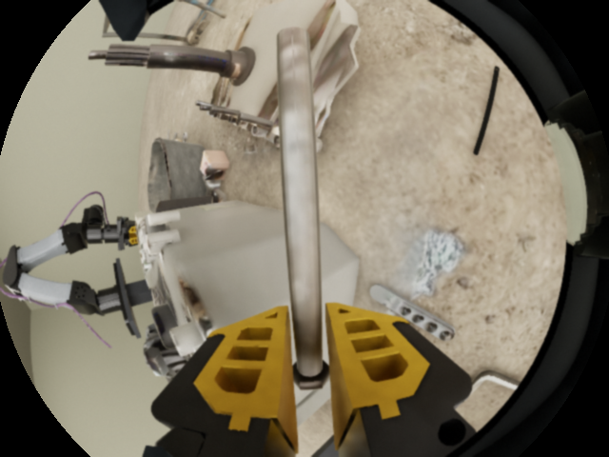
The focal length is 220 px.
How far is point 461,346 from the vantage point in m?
0.207

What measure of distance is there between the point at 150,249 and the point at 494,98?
424 millimetres

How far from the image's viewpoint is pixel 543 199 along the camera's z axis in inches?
4.99

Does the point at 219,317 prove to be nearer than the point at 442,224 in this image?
Yes

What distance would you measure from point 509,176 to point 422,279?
6.57 inches

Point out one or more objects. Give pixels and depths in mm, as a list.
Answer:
- grey holed bar [392, 303]: 270 mm
- long metal rod [302, 149]: 62 mm
- thin black strip [494, 85]: 136 mm

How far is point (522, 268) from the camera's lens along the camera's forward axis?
152 mm

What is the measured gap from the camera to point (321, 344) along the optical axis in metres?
0.081

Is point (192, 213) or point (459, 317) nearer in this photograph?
point (459, 317)

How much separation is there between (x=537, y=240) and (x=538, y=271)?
37 millimetres

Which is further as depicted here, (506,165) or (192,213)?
(192,213)

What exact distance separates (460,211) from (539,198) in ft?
0.342

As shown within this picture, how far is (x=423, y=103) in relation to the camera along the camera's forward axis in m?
0.204

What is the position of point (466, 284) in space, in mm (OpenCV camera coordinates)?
(197, 67, 204)

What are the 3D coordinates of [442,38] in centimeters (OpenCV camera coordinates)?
(17.6, -24.3, 15.8)

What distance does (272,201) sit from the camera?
0.415m

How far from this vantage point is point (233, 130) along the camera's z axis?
1.576ft

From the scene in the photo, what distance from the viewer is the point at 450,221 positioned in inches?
8.34
